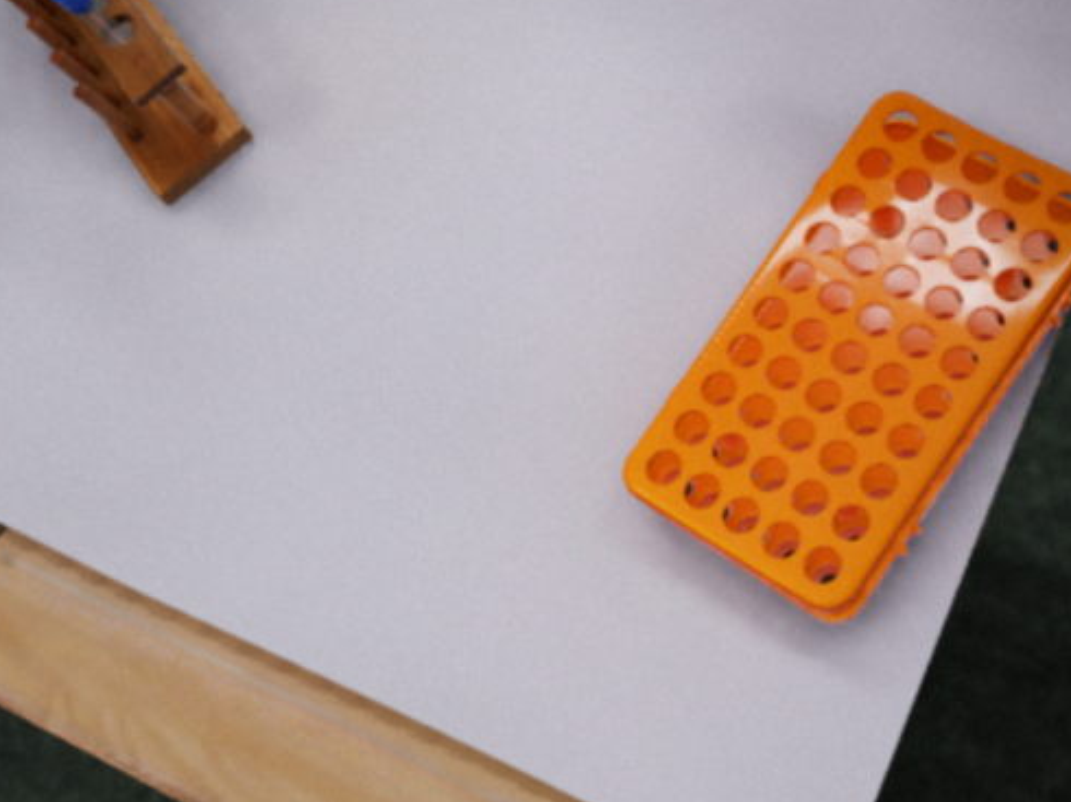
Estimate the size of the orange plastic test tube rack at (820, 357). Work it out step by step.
Real span ≈ 23.7 cm
Edges: (729, 561), (1010, 144)
Apparent span = √((1010 − 729)² + (561 − 144)²) = 503 px
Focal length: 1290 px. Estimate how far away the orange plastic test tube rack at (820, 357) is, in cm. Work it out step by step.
Depth = focal length × real span ÷ apparent span = 1290 × 23.7 ÷ 503 = 60.8 cm
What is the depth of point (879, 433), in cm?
58.7
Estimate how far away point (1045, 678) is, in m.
1.138
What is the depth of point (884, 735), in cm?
60.0
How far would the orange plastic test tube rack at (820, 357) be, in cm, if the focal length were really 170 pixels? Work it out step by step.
Depth = focal length × real span ÷ apparent span = 170 × 23.7 ÷ 503 = 8.0 cm
